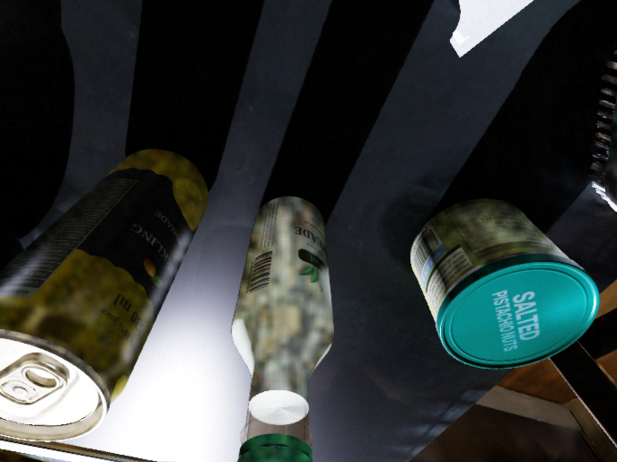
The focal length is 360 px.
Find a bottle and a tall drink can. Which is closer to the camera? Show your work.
Bottle: at (297, 325), depth ~ 14.9 cm
Tall drink can: at (49, 333), depth ~ 10.3 cm
Comparison: 10.3 < 14.9
Answer: tall drink can
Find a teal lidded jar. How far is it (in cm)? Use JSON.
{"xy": [445, 243], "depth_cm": 22.1}
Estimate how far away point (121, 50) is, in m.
0.192
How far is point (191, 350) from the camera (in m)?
0.317
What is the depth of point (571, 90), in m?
0.203
